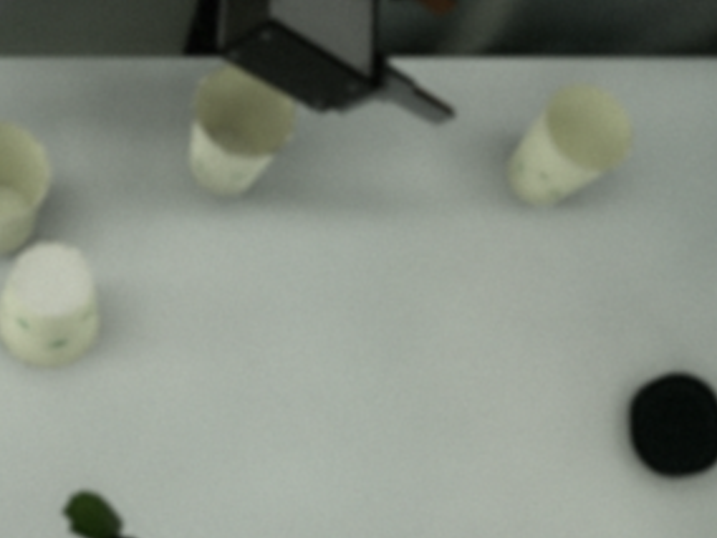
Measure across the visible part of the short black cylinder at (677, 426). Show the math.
Actual size ≈ 8.5 cm
Opposite edges: (677, 371), (677, 479)
Size in pixels = 479 − 371 = 108 px
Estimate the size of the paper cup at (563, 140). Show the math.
Actual size ≈ 9.9 cm
Opposite edges: (507, 171), (623, 108)
Size in pixels = √((623 − 507)² + (171 − 108)²) = 132 px
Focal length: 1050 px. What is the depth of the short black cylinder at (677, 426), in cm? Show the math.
Distance = focal length × actual size ÷ size in pixels = 1050 × 8.5 ÷ 108 = 82.6 cm
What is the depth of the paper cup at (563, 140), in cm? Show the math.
Distance = focal length × actual size ÷ size in pixels = 1050 × 9.9 ÷ 132 = 78.8 cm
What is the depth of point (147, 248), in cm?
78.7
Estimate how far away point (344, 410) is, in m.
0.790
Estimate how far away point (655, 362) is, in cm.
85.3
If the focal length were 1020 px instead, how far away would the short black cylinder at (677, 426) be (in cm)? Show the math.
Distance = focal length × actual size ÷ size in pixels = 1020 × 8.5 ÷ 108 = 80.3 cm
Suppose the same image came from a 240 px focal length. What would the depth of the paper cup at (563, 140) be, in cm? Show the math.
Distance = focal length × actual size ÷ size in pixels = 240 × 9.9 ÷ 132 = 18.0 cm
